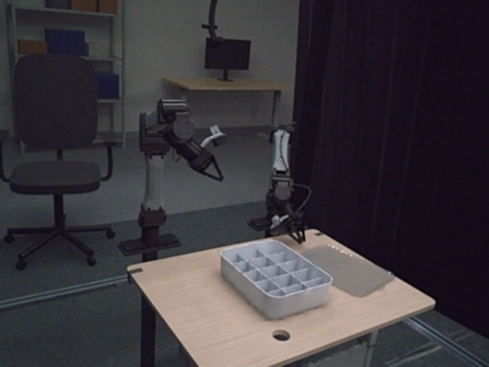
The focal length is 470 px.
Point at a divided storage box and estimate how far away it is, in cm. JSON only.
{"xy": [306, 284], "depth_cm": 140.8}
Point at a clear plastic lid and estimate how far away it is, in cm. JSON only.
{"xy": [364, 276], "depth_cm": 158.2}
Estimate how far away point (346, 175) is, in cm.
307.2
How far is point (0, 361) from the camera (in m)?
1.906
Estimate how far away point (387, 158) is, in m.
2.703
